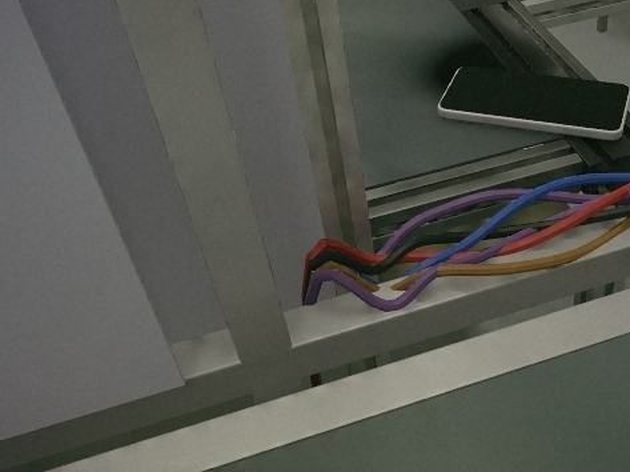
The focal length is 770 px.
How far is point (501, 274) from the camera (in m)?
0.457
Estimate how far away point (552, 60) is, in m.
0.653
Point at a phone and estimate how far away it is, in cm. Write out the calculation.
Pixel: (524, 100)
Edge pixels: (446, 89), (627, 113)
Span in the image = √((627 - 446)² + (113 - 89)²) = 183 px
Real span ≈ 14.0 cm
Distance = focal length · real span / span in the image = 770 · 14.0 / 183 = 58.9 cm
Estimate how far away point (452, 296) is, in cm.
45.7
